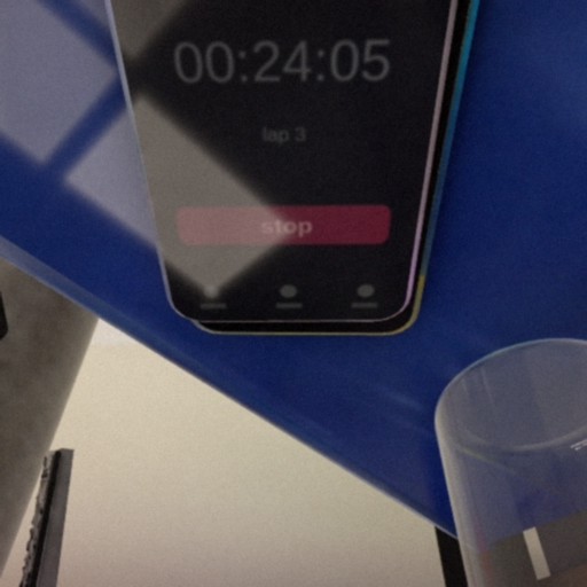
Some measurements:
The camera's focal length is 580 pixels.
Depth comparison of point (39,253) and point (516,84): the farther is point (39,253).
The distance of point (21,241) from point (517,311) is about 18 cm.
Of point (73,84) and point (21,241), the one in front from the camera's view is point (73,84).
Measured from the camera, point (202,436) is 151 cm away.
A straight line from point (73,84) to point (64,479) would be 13 cm long.
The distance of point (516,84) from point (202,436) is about 146 cm.
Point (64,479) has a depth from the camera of 20 cm.
